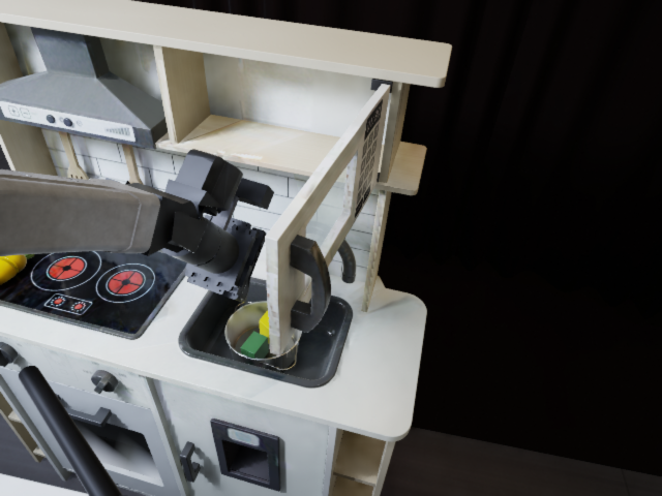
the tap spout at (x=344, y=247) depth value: 28 inches
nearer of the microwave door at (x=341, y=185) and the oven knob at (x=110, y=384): the microwave door
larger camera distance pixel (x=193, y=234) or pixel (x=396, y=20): pixel (x=396, y=20)
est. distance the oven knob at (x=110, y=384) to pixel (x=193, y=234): 15 inches
